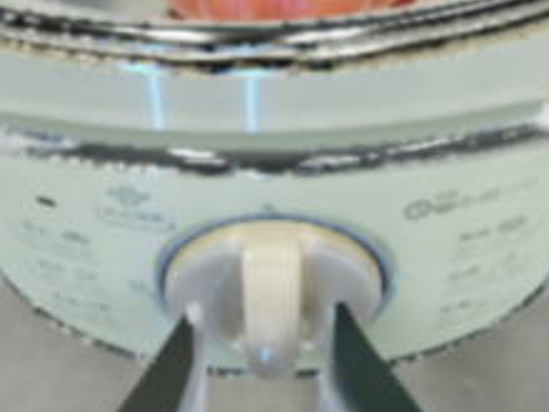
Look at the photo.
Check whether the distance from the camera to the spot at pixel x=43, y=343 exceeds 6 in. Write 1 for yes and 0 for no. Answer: 1
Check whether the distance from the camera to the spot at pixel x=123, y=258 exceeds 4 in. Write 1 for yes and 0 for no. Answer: 1
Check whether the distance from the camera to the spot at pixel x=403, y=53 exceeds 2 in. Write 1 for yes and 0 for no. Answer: 1
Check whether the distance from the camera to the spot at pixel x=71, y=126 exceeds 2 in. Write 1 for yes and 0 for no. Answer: 1
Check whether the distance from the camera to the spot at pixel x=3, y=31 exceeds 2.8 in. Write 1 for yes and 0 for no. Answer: 1
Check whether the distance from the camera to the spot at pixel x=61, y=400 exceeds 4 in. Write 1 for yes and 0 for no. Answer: 1
